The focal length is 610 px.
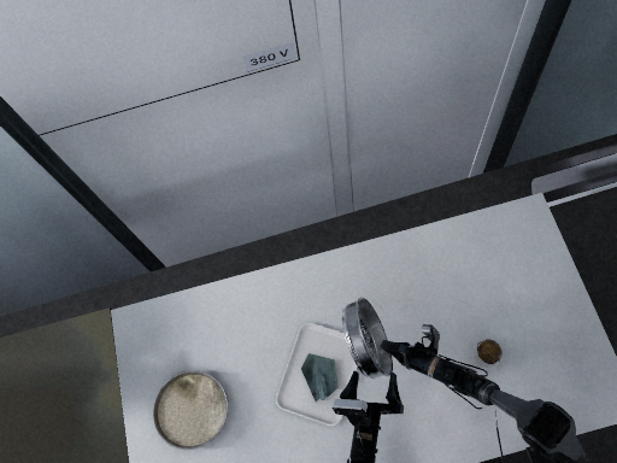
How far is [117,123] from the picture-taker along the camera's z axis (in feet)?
5.760

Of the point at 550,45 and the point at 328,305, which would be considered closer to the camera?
the point at 328,305

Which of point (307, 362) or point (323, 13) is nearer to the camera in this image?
point (323, 13)

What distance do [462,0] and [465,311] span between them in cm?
87.8

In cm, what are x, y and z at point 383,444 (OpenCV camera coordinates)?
(20.6, 58.0, 167.3)

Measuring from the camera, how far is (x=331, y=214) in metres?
2.723

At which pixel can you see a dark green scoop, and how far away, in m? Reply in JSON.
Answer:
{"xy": [315, 375], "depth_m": 1.752}

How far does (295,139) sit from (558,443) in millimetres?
1234

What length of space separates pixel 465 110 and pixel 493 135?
0.993ft

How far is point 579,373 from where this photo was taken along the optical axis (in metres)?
1.699

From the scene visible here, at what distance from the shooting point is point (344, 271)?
1.872m

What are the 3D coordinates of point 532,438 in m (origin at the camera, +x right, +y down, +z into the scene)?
(0.465, 0.430, 1.277)

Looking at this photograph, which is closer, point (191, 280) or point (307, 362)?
point (307, 362)

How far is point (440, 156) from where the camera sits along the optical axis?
250.8 centimetres

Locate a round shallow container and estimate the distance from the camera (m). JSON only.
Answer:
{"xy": [181, 421], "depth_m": 1.718}

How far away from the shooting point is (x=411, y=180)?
2638 millimetres

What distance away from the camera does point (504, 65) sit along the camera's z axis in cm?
204.1

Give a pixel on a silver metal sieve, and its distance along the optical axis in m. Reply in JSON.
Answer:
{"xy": [360, 350], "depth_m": 1.463}

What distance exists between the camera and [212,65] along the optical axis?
164.9cm

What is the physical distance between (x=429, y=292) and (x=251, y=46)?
867 mm
